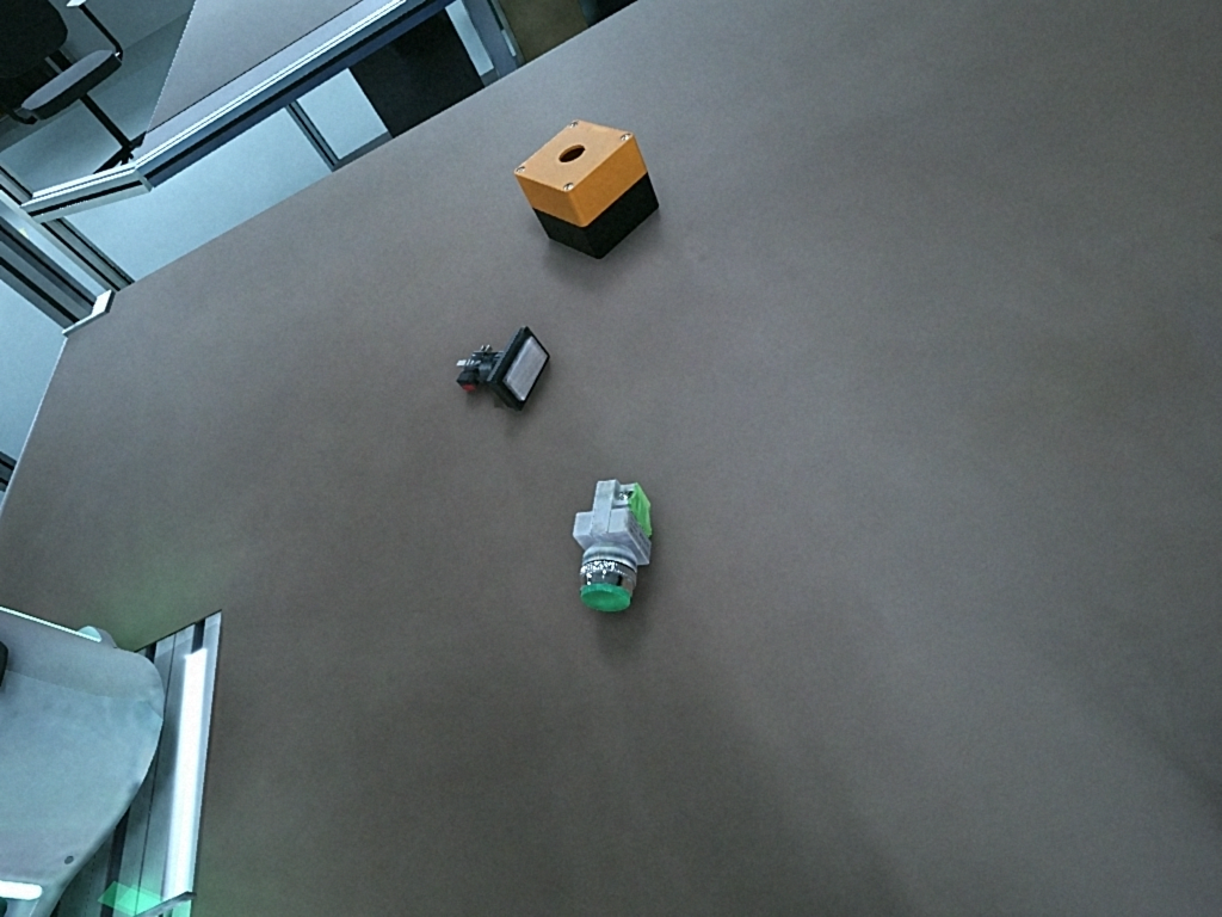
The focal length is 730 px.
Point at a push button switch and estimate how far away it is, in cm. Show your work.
Location: (608, 568)
Edges: (612, 479), (612, 611)
Apparent size = 611 - 479 = 132 px
True size ~ 6.8 cm
Distance = focal length * true size / apparent size = 730 * 6.8 / 132 = 37.6 cm
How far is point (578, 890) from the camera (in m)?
0.311
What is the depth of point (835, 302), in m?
0.456
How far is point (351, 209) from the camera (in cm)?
80.1
